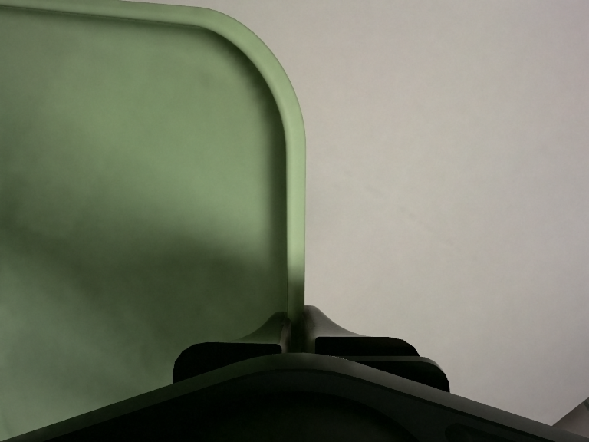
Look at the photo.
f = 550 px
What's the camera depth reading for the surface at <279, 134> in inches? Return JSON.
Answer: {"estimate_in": 6.4}
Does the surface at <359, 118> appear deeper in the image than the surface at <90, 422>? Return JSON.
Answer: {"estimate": true}
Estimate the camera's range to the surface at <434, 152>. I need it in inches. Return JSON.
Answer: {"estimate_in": 14.1}
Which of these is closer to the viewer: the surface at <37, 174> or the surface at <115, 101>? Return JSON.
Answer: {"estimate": "surface at <115, 101>"}
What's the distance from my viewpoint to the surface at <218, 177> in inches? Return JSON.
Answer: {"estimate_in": 7.2}
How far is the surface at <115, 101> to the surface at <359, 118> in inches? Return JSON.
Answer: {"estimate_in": 7.4}
